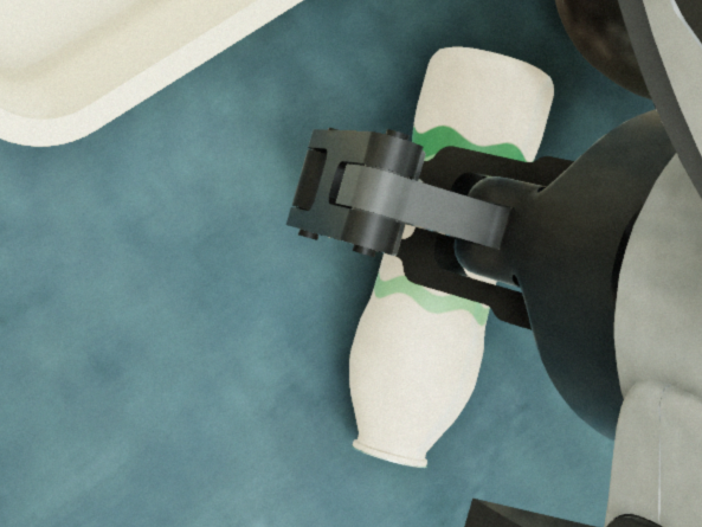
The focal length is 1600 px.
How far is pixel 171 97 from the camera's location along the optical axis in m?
0.44

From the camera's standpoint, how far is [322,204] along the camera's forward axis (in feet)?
1.19

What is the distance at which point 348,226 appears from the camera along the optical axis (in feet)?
1.11

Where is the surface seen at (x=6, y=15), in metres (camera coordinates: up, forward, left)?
(0.065, 0.422, 0.091)

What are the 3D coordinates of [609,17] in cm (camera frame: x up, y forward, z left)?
(6.7, 43.6, -7.0)

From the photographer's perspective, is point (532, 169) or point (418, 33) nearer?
point (532, 169)

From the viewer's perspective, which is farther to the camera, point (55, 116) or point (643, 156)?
point (55, 116)

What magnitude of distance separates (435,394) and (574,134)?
101 millimetres

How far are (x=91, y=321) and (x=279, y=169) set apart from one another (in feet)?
0.23

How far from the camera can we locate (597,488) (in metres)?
0.51

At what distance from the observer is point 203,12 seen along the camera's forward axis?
1.316 feet

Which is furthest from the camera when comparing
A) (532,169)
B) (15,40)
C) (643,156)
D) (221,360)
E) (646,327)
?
(221,360)

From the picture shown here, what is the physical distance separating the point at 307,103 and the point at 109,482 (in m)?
0.12

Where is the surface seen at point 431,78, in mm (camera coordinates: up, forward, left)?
(52, 452, -23)

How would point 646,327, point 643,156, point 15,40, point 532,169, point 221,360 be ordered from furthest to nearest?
1. point 221,360
2. point 15,40
3. point 532,169
4. point 643,156
5. point 646,327

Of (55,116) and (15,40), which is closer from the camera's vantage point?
(55,116)

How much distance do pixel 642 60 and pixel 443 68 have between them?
253 millimetres

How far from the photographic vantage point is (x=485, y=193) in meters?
0.34

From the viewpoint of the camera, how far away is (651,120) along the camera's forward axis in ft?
1.06

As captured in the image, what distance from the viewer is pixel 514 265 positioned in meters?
0.34

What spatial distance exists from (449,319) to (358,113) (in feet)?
0.22

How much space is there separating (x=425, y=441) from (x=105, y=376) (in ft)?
0.30

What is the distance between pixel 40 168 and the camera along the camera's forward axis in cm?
43.2
